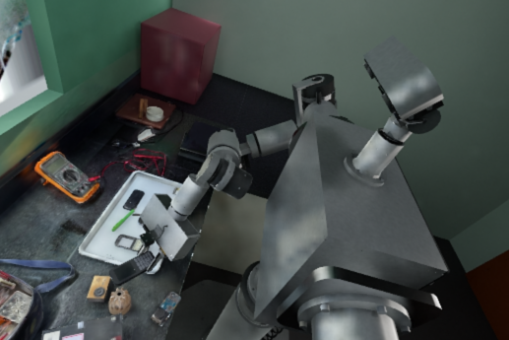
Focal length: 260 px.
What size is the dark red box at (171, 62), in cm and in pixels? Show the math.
Physical size ≈ 52.5 cm
Opposite edges: (162, 94), (187, 12)
Size in the image = √((187 − 162)² + (94 − 12)²) = 86 px
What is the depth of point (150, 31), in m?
1.291
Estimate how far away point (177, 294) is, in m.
0.777
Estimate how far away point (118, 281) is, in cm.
60.1
